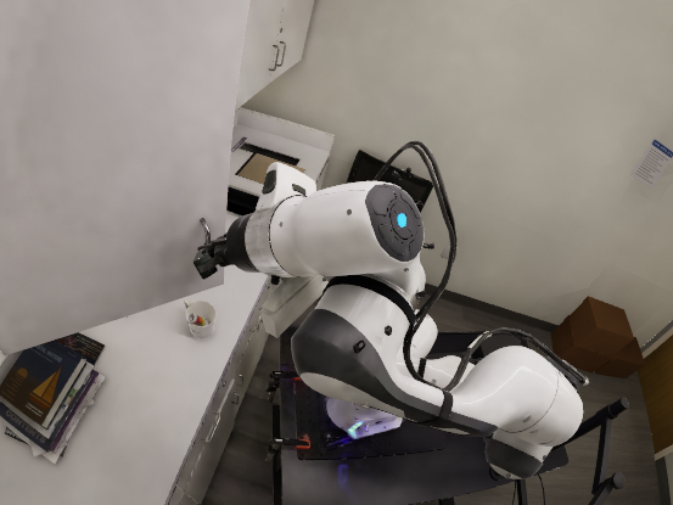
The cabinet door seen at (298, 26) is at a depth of 4.7 feet.
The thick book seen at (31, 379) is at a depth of 2.4 feet.
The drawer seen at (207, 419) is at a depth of 3.3 feet.
